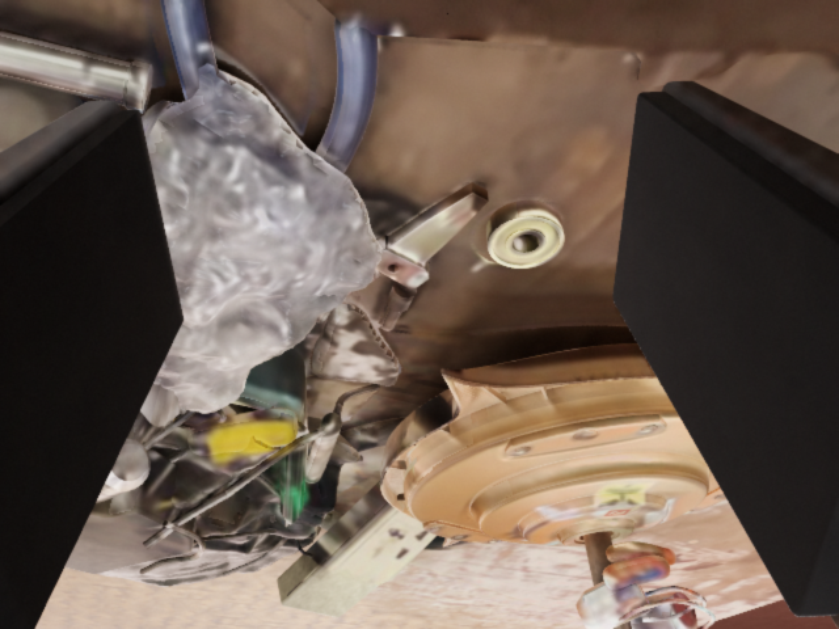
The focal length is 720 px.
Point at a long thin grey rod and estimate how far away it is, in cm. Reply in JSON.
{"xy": [262, 468], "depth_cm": 35.2}
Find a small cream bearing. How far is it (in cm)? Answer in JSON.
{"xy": [542, 220], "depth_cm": 30.1}
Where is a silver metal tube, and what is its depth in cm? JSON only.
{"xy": [114, 79], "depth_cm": 24.0}
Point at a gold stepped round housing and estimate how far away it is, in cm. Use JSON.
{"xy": [553, 476], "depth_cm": 36.8}
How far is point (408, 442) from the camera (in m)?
0.375
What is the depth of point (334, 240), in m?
0.280
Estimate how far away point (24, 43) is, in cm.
23.4
